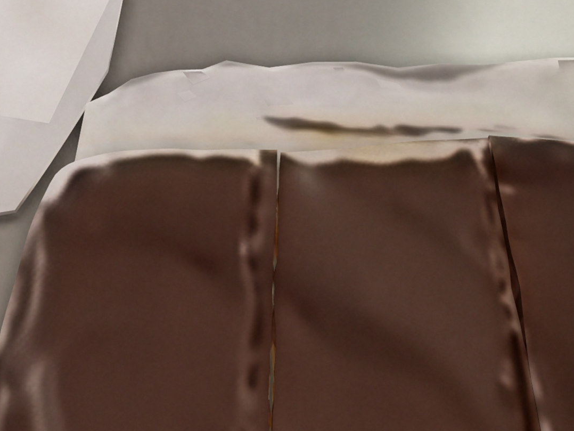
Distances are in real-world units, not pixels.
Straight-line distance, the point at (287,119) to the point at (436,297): 8.5 cm.
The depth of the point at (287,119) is 24.0 cm.
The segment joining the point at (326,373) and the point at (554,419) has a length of 4.6 cm.
